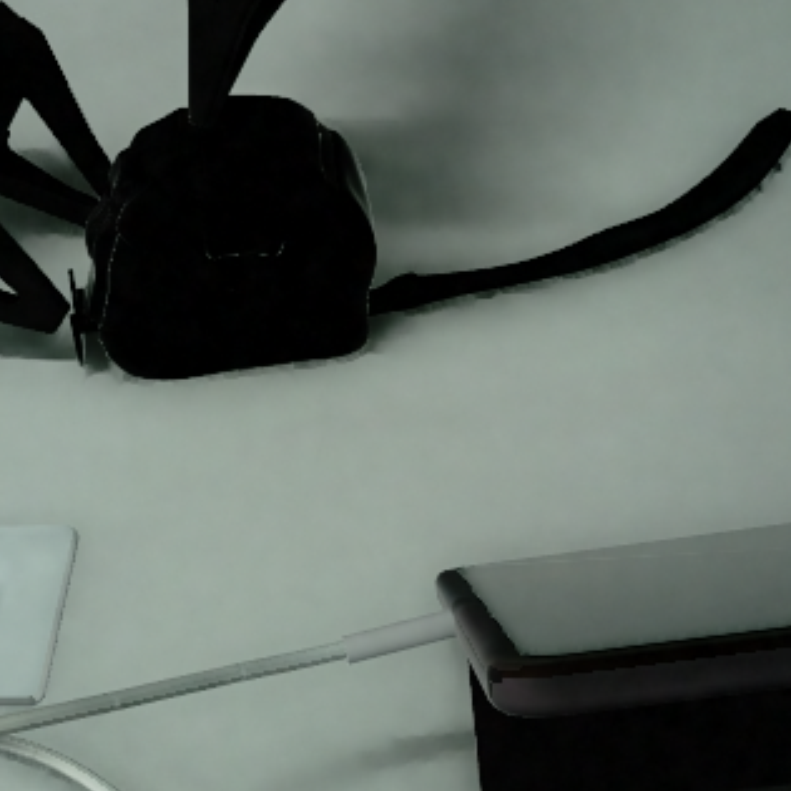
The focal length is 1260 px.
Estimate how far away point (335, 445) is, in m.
0.40
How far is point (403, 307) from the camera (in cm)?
42.7
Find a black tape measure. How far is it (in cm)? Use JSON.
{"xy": [282, 222], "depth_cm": 37.2}
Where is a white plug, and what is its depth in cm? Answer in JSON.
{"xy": [408, 639], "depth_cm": 28.0}
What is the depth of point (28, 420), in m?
0.42
